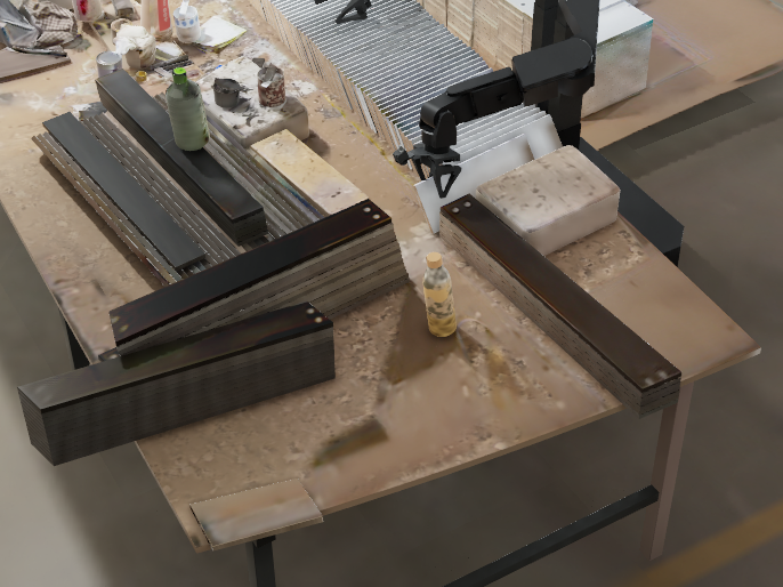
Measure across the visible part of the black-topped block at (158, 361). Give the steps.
Real size ≈ 59.6 cm
Edges: (28, 400), (321, 313)
Apparent size = √((321 − 28)² + (400 − 313)²) = 306 px
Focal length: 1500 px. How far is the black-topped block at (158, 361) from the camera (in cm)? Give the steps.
Depth = focal length × real size / apparent size = 1500 × 59.6 / 306 = 292.2 cm
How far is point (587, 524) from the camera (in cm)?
341.7
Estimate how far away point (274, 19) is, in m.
3.968
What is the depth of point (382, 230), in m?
3.106
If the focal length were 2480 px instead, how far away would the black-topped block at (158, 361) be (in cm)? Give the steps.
Depth = focal length × real size / apparent size = 2480 × 59.6 / 306 = 483.0 cm
